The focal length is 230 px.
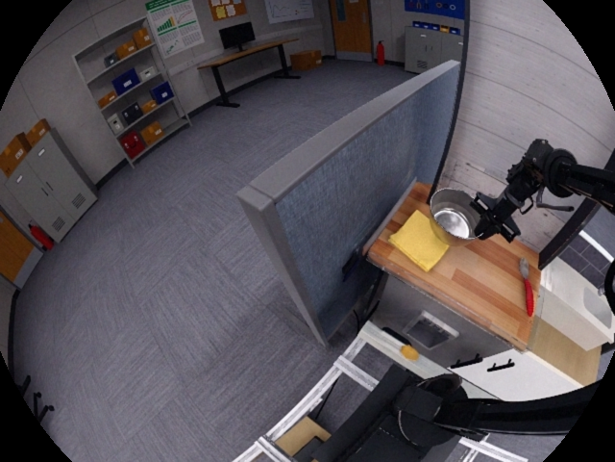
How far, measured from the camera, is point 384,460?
172 mm

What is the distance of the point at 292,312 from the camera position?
3.212 feet

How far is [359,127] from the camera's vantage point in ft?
0.900

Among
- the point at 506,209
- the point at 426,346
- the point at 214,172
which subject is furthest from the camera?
the point at 214,172

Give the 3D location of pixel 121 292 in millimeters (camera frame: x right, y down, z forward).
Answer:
(-1290, 423, 1166)

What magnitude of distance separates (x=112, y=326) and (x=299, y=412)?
148.3cm

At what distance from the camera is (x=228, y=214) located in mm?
1434

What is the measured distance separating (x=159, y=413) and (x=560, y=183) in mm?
1462

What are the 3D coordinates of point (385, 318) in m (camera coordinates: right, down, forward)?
(0.242, 0.268, 0.638)

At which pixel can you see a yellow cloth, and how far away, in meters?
(420, 234), 0.424 meters

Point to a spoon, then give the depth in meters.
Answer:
(528, 290), 0.290 meters

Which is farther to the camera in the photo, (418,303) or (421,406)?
(418,303)

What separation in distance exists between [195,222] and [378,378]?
1418 millimetres

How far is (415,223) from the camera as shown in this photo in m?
0.441

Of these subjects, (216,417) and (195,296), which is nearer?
(216,417)

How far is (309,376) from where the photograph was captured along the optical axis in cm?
79.1

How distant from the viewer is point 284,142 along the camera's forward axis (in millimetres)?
1883

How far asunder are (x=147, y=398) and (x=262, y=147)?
2.023 m

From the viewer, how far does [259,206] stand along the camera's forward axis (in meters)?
0.208
